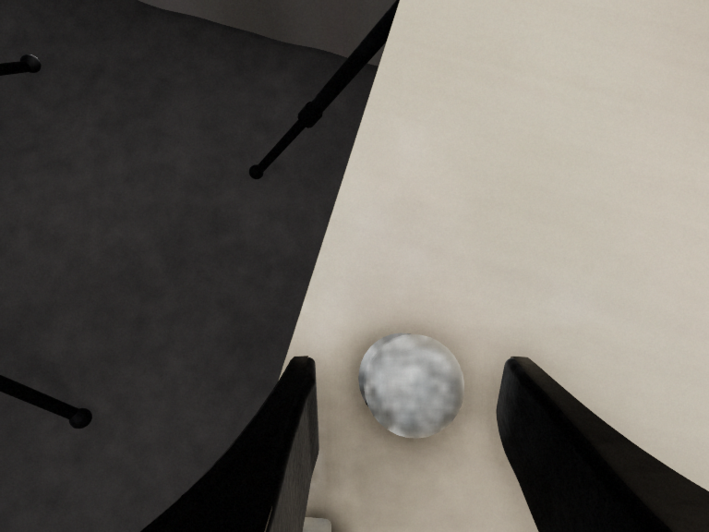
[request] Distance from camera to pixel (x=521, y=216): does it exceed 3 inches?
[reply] yes
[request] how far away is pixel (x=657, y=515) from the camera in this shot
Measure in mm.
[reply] about 62 millimetres
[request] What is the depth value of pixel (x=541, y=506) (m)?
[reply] about 0.094 metres
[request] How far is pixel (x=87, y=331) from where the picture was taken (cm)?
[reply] about 86.9 centimetres
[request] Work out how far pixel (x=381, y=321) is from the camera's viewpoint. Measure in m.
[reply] about 0.142 metres
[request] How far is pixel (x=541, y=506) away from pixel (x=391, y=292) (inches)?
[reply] about 2.8 inches
